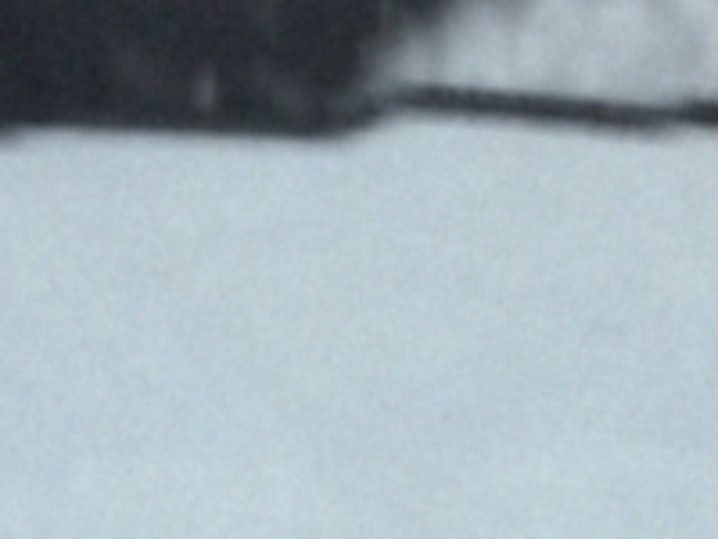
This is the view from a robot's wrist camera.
Input: From this vantage point, how far off is point (281, 26)? Round it. Don't use digits.
Output: three inches
Input: the depth at point (454, 335)? Round it. Don't use digits.
Output: three inches
Input: For this image, determine the depth of point (310, 432). Round it. Don't use digits.
Output: three inches
